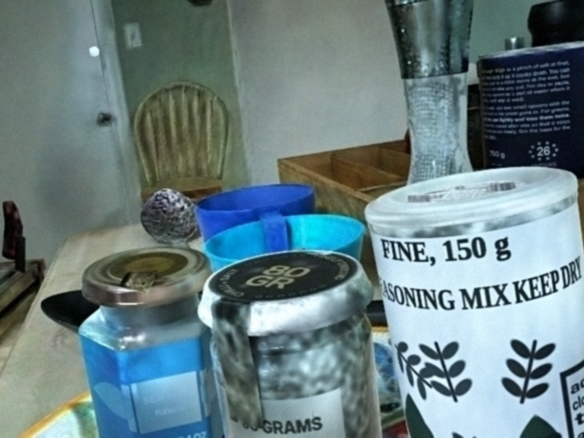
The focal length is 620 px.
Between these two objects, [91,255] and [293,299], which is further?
[91,255]

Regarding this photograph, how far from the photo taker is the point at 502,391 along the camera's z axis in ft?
0.451

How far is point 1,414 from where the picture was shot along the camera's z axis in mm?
320

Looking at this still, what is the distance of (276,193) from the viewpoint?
59.8 cm

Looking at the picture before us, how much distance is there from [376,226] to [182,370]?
11.6cm

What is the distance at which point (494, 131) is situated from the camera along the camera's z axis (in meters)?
0.481

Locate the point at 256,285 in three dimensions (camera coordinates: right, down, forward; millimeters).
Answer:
(-11, 20, 191)

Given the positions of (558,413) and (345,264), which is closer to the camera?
(558,413)

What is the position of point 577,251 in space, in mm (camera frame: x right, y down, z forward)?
(64, 7, 140)

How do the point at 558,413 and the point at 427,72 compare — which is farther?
the point at 427,72

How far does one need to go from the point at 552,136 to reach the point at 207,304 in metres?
0.354

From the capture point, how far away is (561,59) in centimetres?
44.4

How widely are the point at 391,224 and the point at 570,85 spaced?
1.201ft

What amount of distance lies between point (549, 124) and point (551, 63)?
4.3 cm

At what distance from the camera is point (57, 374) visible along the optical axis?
36.0cm

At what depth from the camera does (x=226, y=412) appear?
0.635 feet

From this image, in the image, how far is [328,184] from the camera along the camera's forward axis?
0.565 meters
